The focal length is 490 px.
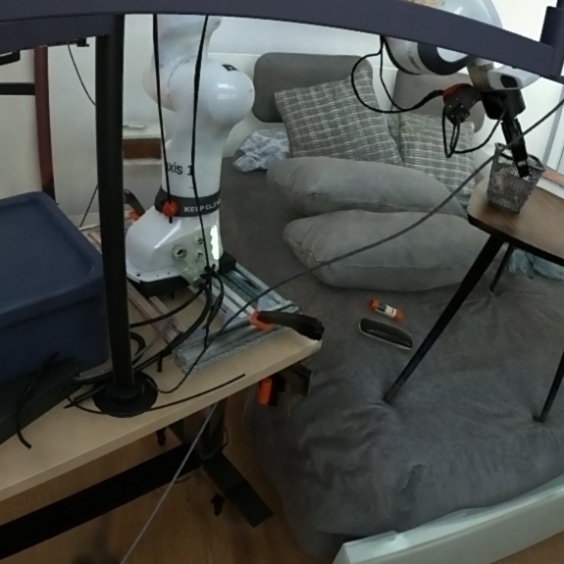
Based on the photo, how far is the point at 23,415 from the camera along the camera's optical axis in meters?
0.597

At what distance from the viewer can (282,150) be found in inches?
87.28

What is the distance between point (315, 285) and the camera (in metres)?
1.435

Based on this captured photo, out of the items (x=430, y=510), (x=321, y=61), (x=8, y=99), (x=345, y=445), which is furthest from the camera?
(x=321, y=61)

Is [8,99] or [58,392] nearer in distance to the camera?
[58,392]

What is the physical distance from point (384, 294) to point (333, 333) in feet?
0.968

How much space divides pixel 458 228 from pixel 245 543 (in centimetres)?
119.4

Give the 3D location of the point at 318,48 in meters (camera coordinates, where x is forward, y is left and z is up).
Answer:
(2.472, -0.215, 1.287)

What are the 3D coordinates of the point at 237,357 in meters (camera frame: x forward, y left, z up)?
(0.807, 0.074, -0.127)

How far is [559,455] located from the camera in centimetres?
105.4

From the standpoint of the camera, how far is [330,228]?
141.0cm

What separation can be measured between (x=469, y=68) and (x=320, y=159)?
93.0 cm

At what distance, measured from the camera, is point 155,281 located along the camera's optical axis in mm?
859

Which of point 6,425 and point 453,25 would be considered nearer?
point 453,25

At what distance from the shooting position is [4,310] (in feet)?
1.846

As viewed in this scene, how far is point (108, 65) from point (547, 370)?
1.349 meters

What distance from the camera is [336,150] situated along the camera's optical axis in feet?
6.988
